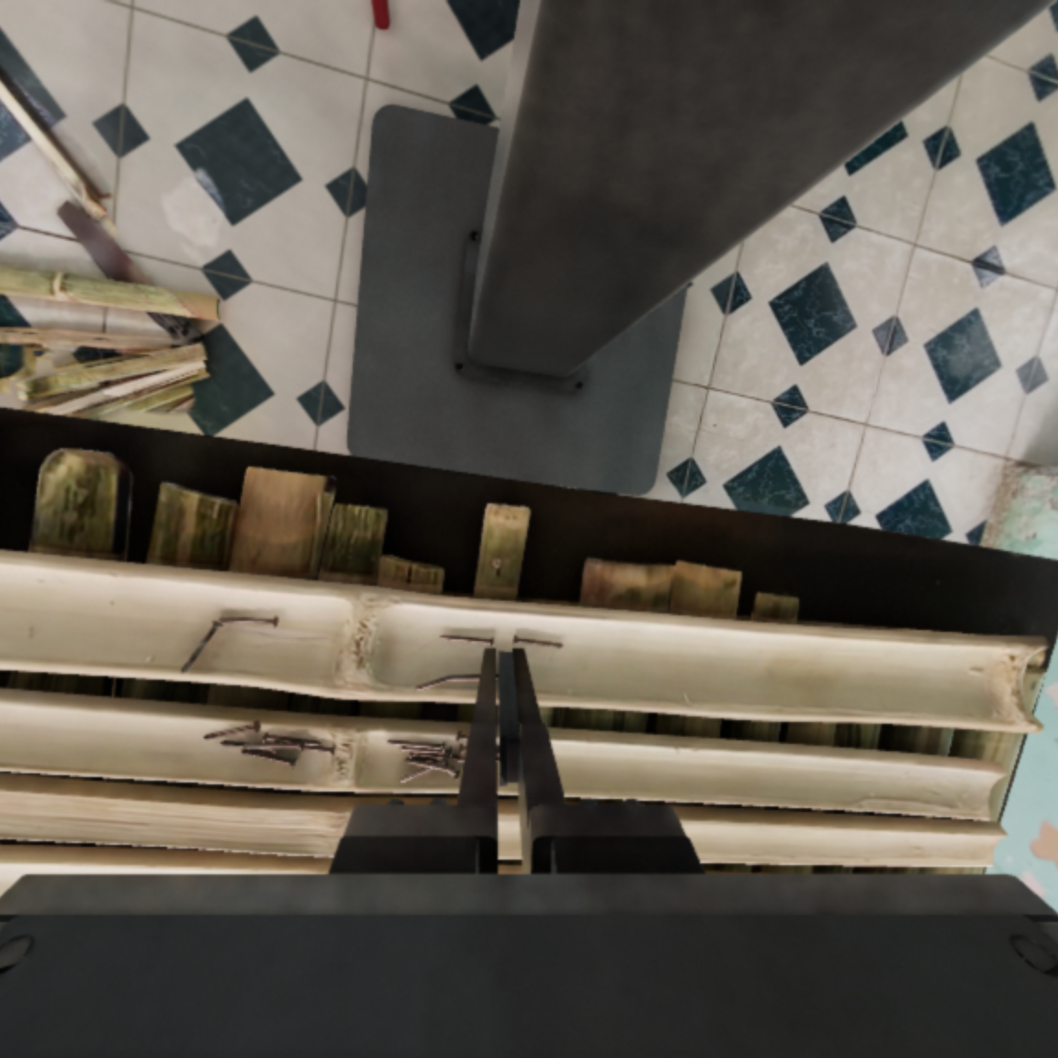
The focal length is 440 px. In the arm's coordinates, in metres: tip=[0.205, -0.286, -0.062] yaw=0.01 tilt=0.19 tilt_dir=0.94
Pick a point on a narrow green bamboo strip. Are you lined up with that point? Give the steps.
Narrow green bamboo strip: at (506, 533)
Spot straight below the gripper: (494, 637)
Offset right in the picture ≈ 0.005 m
Offset up in the picture ≈ 0.042 m
Picture right, in the arm's axes = (cos(yaw), sin(yaw)) = (cos(0.01), sin(0.01)) = (1.000, 0.010)
Picture up, in the arm's axes = (-sin(yaw), cos(yaw)) = (-0.010, 1.000)
Move = offset right × picture right + offset up × picture up = 0.005 × (1.000, 0.010) + 0.042 × (-0.010, 1.000) = (0.005, 0.042) m
Goal = tip + move = (0.205, -0.286) + (0.005, 0.042) = (0.210, -0.244) m
Length of the move = √(0.005² + 0.042²) = 0.042 m
Lined up (within 0.02 m)? 0.042 ≥ 0.02, so no
